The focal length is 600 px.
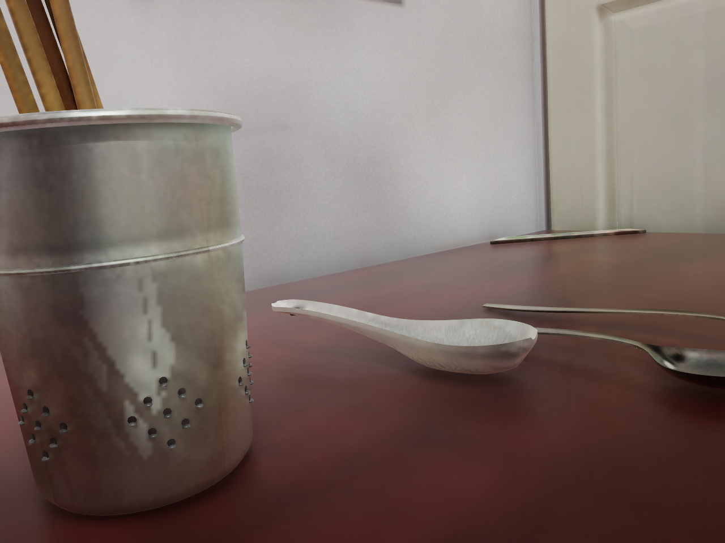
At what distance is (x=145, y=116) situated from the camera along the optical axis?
0.152 metres

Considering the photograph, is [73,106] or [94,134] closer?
[94,134]

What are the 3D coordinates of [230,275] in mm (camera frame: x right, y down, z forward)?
(-40, 1, 183)

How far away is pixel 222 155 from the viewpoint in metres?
0.179

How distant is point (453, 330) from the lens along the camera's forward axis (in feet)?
0.952

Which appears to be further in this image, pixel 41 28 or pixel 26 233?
pixel 41 28

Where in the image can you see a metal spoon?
(686, 314)

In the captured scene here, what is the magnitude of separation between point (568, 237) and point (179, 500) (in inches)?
23.37

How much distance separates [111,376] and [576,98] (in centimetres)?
72.2

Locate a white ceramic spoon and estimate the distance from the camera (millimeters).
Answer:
(469, 349), 245 millimeters

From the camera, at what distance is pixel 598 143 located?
740 mm

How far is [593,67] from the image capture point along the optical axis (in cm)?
73.0

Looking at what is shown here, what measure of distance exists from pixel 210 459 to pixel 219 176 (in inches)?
3.31

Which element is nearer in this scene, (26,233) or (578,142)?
(26,233)

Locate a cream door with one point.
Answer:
[580,199]

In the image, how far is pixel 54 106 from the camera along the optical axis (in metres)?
0.210

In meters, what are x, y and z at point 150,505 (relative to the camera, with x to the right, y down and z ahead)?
(-0.061, 0.067, 0.173)

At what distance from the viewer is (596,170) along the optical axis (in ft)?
2.455

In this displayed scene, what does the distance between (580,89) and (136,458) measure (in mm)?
724

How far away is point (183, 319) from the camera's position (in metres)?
0.168

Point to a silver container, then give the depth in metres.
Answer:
(79, 363), 0.159 metres
